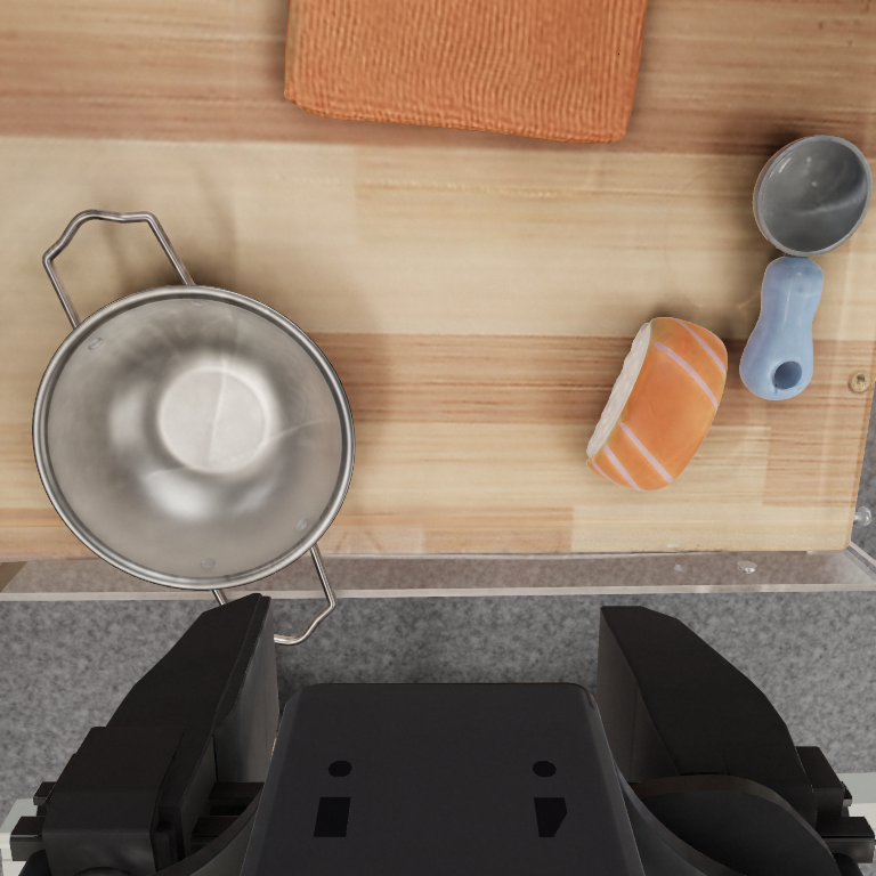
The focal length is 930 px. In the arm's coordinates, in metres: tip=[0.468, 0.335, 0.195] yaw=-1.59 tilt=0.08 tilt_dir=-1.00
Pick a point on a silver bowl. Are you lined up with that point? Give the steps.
Silver bowl: at (237, 429)
Where the gripper would land: (405, 412)
Error right in the image ≈ -0.056 m
Error up in the image ≈ -0.005 m
Image right, in the arm's axes = (cos(yaw), sin(yaw)) = (cos(-1.59), sin(-1.59)) = (-0.019, -1.000)
Image up, in the arm's axes = (-sin(yaw), cos(yaw)) = (1.000, -0.019)
Move = error right × image right + error up × image up = -0.056 × (-0.019, -1.000) + (-0.005) × (1.000, -0.019) = (-0.004, 0.056) m
New position = tip + move = (0.468, 0.335) + (-0.004, 0.056) = (0.464, 0.391) m
Length of the move = √((-0.004)² + 0.056²) = 0.056 m
Lined up (within 0.02 m)? 0.056 ≥ 0.02, so no
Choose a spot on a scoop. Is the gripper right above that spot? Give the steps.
Scoop: at (813, 184)
Where the gripper would land: (405, 412)
Error right in the image ≈ 0.133 m
Error up in the image ≈ 0.075 m
Image right, in the arm's axes = (cos(yaw), sin(yaw)) = (cos(-1.59), sin(-1.59)) = (-0.019, -1.000)
Image up, in the arm's axes = (-sin(yaw), cos(yaw)) = (1.000, -0.019)
Move = error right × image right + error up × image up = 0.133 × (-0.019, -1.000) + 0.075 × (1.000, -0.019) = (0.072, -0.134) m
New position = tip + move = (0.468, 0.335) + (0.072, -0.134) = (0.540, 0.201) m
Length of the move = √(0.072² + (-0.134)²) = 0.152 m
Lined up (within 0.02 m)? 0.152 ≥ 0.02, so no
